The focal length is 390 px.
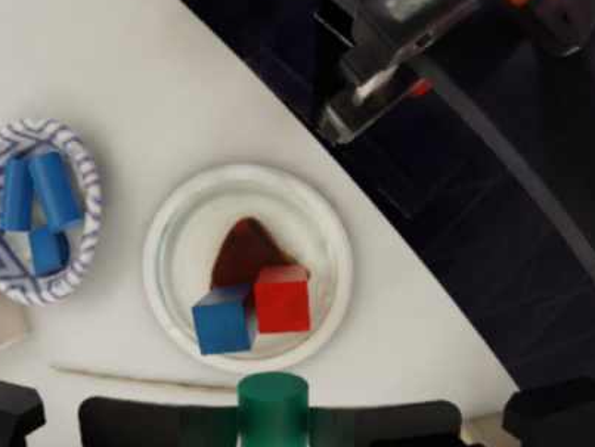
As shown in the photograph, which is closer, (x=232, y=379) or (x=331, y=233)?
(x=331, y=233)

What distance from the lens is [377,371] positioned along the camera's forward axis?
0.29 metres

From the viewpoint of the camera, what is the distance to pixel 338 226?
10.41 inches

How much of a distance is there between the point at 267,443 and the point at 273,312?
83 mm

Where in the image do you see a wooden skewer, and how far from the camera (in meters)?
[132,381], 0.290 meters

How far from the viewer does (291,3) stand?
99.9cm

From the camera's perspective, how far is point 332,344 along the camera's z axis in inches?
11.31

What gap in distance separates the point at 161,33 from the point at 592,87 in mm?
298

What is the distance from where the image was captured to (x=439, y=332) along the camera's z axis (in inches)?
11.19

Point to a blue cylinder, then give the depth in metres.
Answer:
(18, 222), 0.263 metres

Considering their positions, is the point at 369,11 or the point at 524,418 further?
the point at 369,11

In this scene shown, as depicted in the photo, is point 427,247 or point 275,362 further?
point 427,247

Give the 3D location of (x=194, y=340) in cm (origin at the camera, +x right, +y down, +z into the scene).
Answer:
(-7.6, 8.7, 27.5)

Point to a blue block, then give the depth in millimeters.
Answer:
(213, 317), 212 millimeters

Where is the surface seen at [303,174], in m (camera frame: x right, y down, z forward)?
(0.004, -0.035, 0.281)

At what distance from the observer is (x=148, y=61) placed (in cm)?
27.9

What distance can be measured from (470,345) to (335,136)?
0.664ft

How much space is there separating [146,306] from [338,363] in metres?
0.16

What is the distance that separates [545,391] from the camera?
3.16 inches

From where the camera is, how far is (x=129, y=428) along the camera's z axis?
0.276 feet
